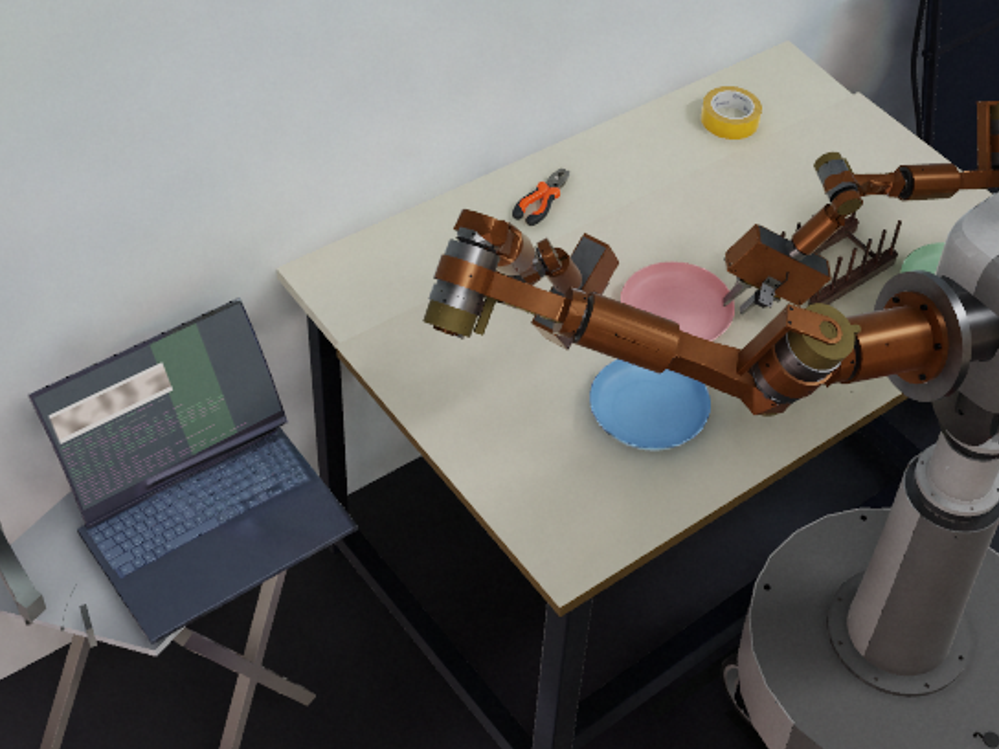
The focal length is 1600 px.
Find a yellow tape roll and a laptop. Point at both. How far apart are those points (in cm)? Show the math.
Yellow tape roll: at (715, 125), depth ≈ 303.8 cm
Laptop: at (144, 448), depth ≈ 252.9 cm
Offset across the image ≈ 108.2 cm
Depth offset = 303.8 − 252.9 = 50.9 cm
Distance = √(offset across the image² + depth offset²) = √(108.2² + 50.9²) = 119.6 cm
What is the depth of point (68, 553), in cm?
247.5
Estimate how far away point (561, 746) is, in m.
2.693
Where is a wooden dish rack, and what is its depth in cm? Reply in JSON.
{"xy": [875, 263], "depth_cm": 281.9}
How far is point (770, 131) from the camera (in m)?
3.077
